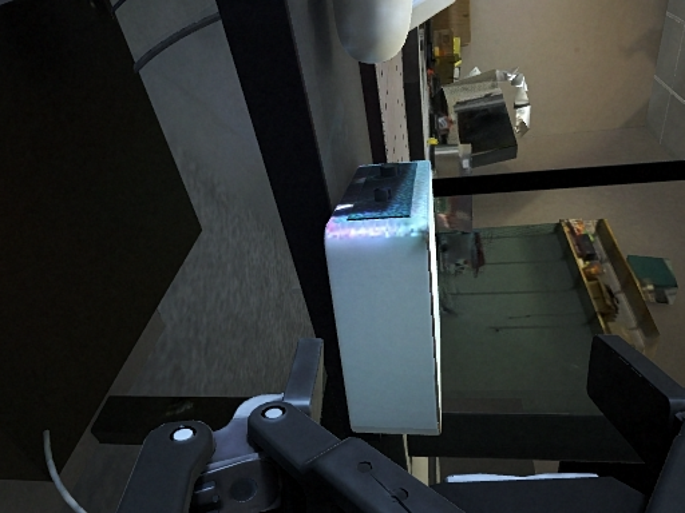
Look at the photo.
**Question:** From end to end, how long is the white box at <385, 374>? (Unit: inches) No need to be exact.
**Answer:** 6

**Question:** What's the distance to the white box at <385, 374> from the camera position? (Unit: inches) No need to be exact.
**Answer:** 9

